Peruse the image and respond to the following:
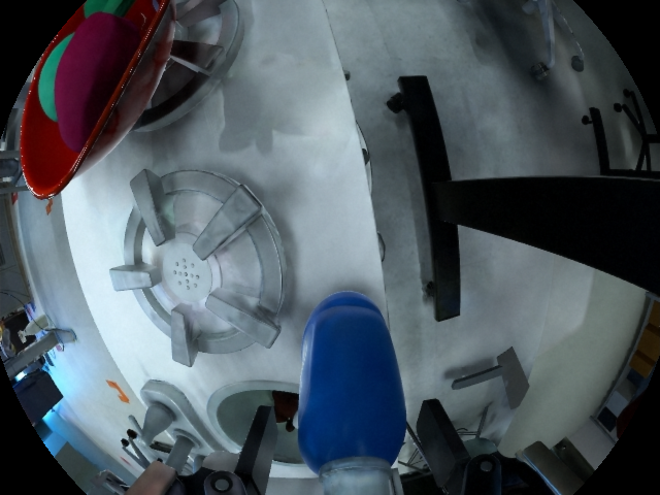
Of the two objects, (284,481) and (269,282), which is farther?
(284,481)

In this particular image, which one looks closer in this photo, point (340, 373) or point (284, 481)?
point (340, 373)

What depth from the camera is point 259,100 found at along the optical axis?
0.409 ft

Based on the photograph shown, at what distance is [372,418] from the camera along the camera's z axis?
0.063m

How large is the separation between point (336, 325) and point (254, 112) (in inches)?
5.13

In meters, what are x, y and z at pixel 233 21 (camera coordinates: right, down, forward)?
(-0.065, -0.152, 0.099)

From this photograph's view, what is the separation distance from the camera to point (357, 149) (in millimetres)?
132

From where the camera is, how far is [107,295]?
6.07 inches

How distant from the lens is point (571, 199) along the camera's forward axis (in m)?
0.137

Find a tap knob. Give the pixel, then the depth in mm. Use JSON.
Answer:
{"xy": [154, 415], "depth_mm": 144}

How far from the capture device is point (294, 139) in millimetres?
131

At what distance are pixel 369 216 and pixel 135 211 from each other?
0.160m

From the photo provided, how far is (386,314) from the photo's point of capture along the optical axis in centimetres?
15.4

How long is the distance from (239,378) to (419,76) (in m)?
0.626

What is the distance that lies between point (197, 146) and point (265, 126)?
4.8 cm

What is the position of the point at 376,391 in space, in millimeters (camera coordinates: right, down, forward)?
(16, 50, 71)

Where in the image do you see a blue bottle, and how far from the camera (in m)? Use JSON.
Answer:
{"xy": [357, 396], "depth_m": 0.069}

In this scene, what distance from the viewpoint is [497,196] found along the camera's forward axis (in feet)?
0.855

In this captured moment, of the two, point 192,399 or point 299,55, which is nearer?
point 299,55
